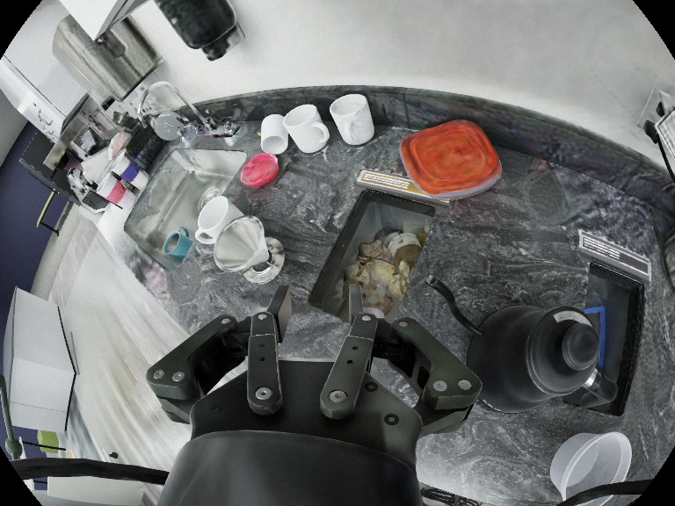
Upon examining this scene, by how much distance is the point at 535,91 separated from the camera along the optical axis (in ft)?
1.015

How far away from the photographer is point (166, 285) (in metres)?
0.575

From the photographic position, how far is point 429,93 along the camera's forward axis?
42.8cm

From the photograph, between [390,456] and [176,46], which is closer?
[390,456]

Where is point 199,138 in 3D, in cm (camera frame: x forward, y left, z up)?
(84.4, 51.6, 42.7)

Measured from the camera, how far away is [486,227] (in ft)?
1.292

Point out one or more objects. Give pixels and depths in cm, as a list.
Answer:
- steel coffee dripper (240, 251): 47.9 cm
- white mug (213, 220): 52.4 cm
- black kettle lid (562, 363): 15.6 cm

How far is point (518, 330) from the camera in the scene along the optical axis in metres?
0.215

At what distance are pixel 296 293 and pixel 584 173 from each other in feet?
2.025

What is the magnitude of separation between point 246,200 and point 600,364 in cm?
90.2

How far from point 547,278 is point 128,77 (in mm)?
1135

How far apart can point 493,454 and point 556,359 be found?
215 millimetres

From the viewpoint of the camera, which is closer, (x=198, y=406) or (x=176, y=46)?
(x=198, y=406)

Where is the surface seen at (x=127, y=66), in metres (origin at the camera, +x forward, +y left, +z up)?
(0.491, 0.635, 0.566)

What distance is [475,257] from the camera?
381mm

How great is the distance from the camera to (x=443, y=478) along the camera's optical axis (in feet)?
0.857

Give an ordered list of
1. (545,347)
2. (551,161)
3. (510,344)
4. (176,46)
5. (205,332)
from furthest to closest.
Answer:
(176,46) → (551,161) → (510,344) → (545,347) → (205,332)

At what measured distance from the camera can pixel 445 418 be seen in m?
0.082
